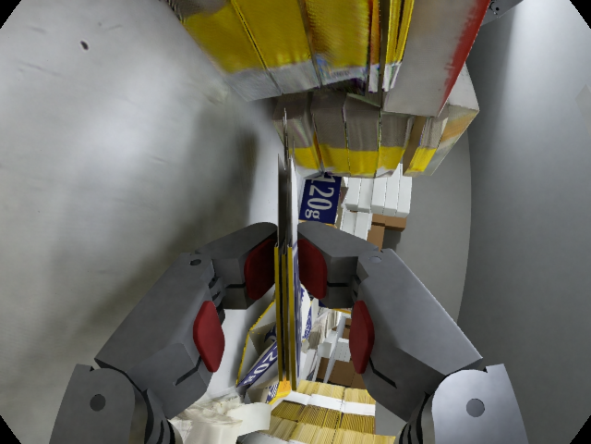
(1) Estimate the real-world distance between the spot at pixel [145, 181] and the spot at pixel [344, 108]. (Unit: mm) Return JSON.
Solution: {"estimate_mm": 209}
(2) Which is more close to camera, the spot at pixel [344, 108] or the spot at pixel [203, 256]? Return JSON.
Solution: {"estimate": "spot at pixel [203, 256]"}
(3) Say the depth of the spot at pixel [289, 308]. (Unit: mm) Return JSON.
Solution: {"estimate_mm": 95}
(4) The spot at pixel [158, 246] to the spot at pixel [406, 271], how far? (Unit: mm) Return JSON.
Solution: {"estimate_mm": 155}
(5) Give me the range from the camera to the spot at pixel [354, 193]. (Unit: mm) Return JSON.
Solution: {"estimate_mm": 1046}
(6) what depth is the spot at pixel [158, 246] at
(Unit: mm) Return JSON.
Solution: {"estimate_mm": 152}
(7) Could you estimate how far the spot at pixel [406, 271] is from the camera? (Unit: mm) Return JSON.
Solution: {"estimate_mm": 97}
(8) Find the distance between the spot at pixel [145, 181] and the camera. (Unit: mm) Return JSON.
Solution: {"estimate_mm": 134}
